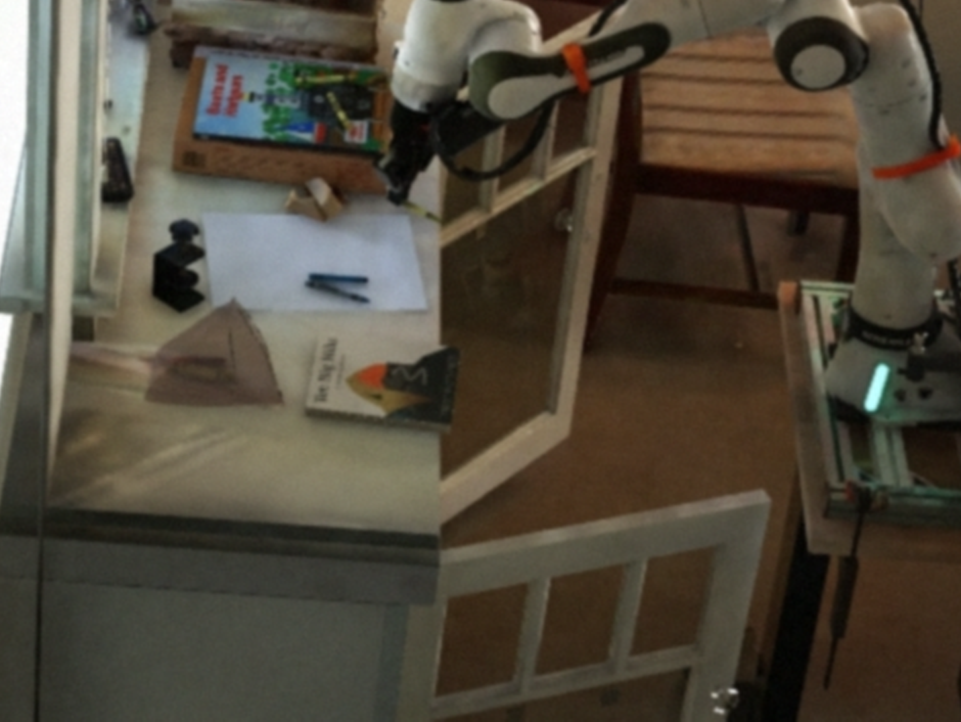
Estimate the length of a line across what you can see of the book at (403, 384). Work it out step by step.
Physical size ≈ 18.0 cm
Opposite edges: (313, 373), (455, 391)
Apparent size = √((455 - 313)² + (391 - 373)²) = 143 px
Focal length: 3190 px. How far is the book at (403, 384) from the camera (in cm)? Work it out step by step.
Distance = focal length · physical size / apparent size = 3190 · 18.0 / 143 = 401.5 cm
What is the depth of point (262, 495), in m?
3.813
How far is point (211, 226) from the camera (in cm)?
424.9
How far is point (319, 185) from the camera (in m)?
4.283
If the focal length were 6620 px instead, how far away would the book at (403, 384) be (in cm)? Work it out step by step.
Distance = focal length · physical size / apparent size = 6620 · 18.0 / 143 = 833.3 cm
